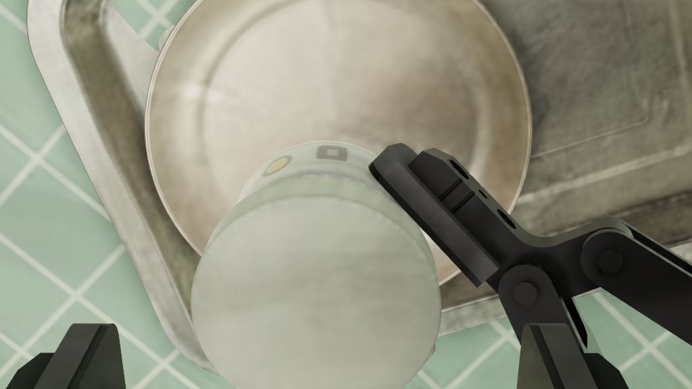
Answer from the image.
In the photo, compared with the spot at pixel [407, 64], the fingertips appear lower.
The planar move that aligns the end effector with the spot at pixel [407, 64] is 2.7 cm right and 1.5 cm up.
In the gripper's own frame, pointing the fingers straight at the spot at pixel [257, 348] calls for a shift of 1.4 cm left and 1.2 cm down.
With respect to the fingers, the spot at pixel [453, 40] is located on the right.
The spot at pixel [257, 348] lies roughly 3.0 cm from the fingertips.
